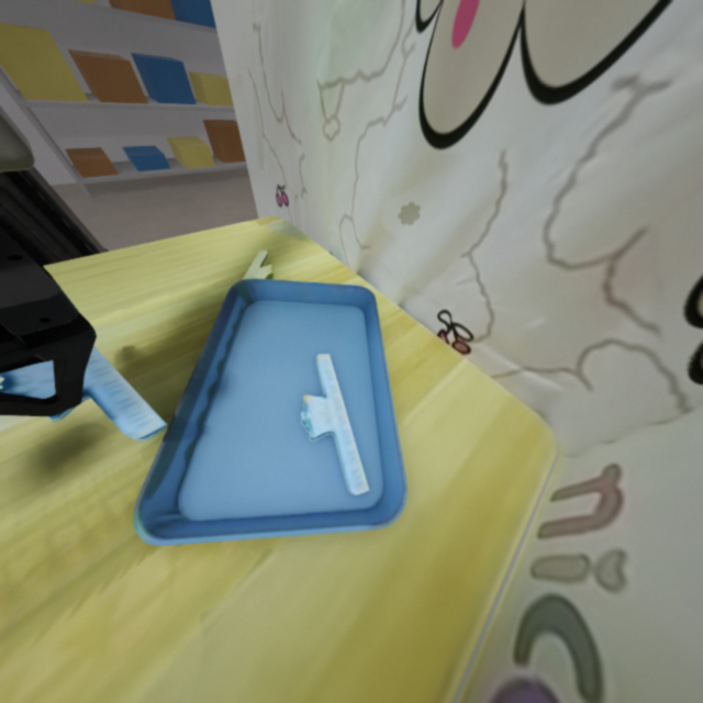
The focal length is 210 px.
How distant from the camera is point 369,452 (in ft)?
0.667

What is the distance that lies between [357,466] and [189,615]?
0.457 ft

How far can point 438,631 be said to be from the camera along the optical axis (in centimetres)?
14.5

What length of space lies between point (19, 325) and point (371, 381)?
0.229m

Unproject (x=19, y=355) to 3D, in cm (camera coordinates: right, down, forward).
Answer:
(-14.7, 0.2, 9.4)

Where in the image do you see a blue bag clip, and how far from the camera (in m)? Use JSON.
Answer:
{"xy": [111, 393], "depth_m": 0.149}

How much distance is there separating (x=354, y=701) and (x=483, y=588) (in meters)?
0.108

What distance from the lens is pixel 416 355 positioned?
0.282 metres

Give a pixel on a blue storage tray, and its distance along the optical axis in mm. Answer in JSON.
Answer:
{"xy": [263, 472], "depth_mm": 184}

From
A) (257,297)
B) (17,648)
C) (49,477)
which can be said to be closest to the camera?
(17,648)

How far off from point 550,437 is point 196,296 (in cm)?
47.7

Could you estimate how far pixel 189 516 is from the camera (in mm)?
162

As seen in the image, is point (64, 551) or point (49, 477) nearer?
point (64, 551)

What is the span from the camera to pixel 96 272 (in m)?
0.303

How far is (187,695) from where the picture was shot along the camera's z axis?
0.120 meters

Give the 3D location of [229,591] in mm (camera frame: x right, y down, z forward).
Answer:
(-83, 163, 144)

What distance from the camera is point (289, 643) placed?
0.135 metres

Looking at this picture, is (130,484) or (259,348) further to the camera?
(259,348)

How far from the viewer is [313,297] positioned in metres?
0.304
